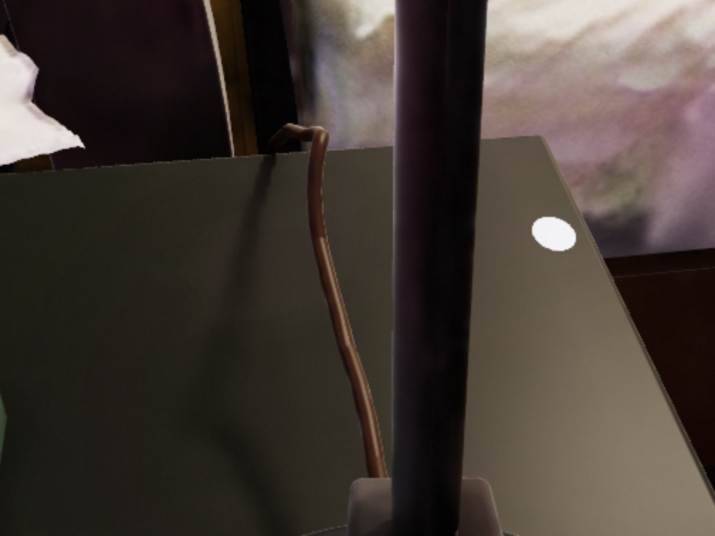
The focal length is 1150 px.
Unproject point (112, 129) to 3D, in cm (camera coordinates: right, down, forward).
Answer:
(-12.9, -7.3, 60.5)

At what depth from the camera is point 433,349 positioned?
0.140 metres

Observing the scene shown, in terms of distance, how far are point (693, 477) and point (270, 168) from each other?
21.7 centimetres

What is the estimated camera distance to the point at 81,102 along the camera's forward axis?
594 mm

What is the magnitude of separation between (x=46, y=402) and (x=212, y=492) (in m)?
0.068

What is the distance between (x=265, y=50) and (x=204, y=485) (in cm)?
86.6

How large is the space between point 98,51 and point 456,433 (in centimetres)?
47.0

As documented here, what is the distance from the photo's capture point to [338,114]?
693 mm

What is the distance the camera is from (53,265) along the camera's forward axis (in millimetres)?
422

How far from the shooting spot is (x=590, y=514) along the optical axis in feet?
1.066

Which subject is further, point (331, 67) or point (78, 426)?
point (331, 67)

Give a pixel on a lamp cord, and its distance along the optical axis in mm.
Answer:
[317, 145], 351 mm

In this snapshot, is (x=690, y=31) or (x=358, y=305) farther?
(x=690, y=31)

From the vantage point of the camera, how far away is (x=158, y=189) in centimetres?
46.1

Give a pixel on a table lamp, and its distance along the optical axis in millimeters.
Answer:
(447, 220), 130 millimeters

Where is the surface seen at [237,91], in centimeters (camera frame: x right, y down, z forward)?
(-19.7, -29.1, 188.8)

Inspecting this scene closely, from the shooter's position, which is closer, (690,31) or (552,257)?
(552,257)

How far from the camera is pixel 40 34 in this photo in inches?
22.38

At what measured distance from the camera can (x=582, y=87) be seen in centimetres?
68.6
